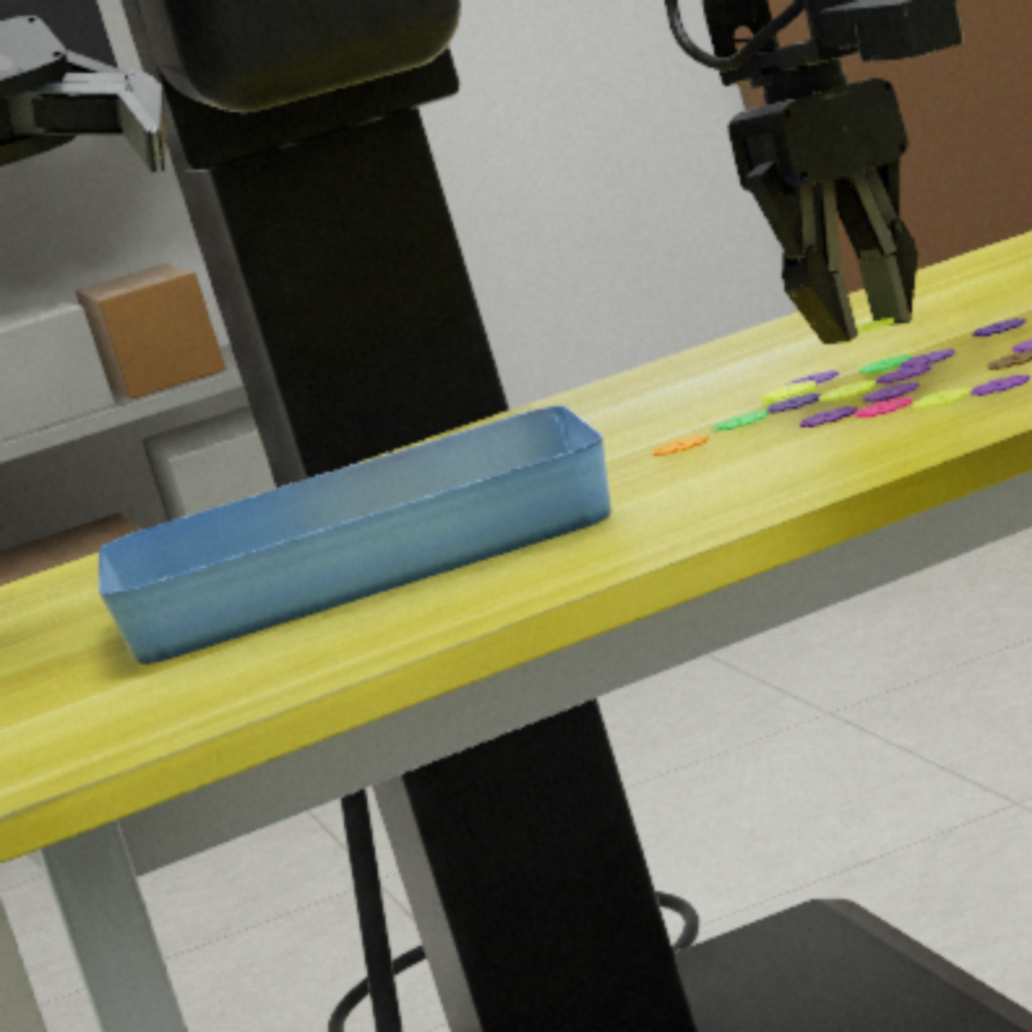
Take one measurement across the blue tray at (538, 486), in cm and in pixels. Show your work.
True span ≈ 25.6 cm
Edges: (107, 609), (604, 456)
Span in the image = √((604 - 107)² + (609 - 456)²) = 520 px
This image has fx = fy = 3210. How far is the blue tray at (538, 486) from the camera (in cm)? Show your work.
Distance from the camera = focal length · true span / span in the image = 3210 · 25.6 / 520 = 158.0 cm
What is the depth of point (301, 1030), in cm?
337.0
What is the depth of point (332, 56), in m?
1.976
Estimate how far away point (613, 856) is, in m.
2.278
